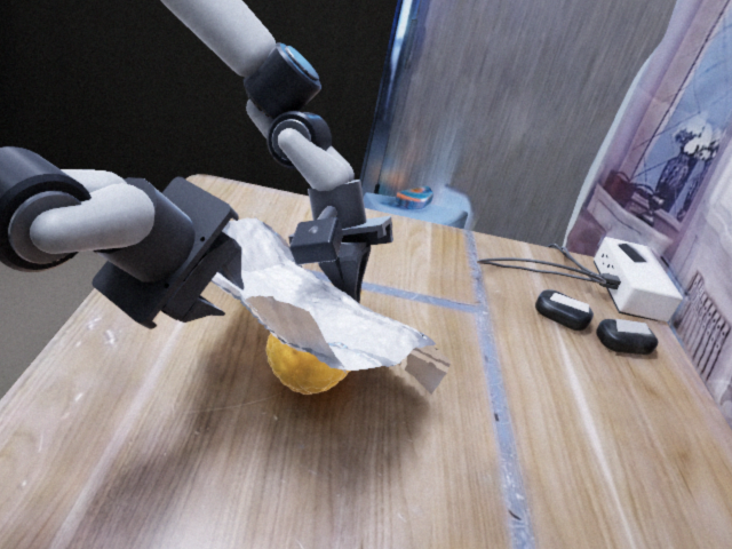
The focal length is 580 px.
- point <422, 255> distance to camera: 0.85 m
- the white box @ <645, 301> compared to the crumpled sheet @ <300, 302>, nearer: the crumpled sheet
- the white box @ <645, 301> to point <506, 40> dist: 1.36 m
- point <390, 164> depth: 2.17 m
